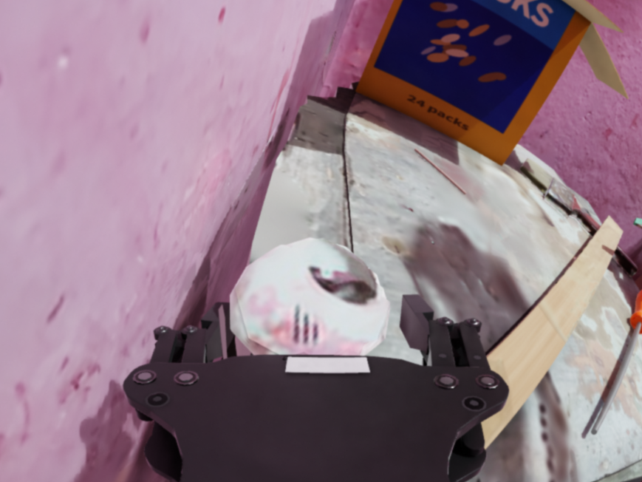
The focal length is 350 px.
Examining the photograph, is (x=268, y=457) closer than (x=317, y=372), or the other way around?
(x=268, y=457)

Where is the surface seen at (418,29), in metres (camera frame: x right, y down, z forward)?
(0.113, -0.241, 0.336)

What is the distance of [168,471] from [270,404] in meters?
0.03

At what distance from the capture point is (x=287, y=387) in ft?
0.23

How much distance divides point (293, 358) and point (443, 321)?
0.06 metres

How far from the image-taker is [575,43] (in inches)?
11.02

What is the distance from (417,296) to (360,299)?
26mm

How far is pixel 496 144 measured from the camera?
396 millimetres

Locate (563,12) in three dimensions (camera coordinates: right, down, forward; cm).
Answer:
(27.5, -25.6, 26.3)

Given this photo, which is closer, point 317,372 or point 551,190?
point 317,372

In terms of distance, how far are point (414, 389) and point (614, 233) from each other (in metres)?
0.51

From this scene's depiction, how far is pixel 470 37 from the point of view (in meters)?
0.32

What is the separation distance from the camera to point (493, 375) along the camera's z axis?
0.239ft

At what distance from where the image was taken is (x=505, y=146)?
0.39 meters

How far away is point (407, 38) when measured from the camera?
1.136ft

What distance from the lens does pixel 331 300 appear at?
12.4 centimetres

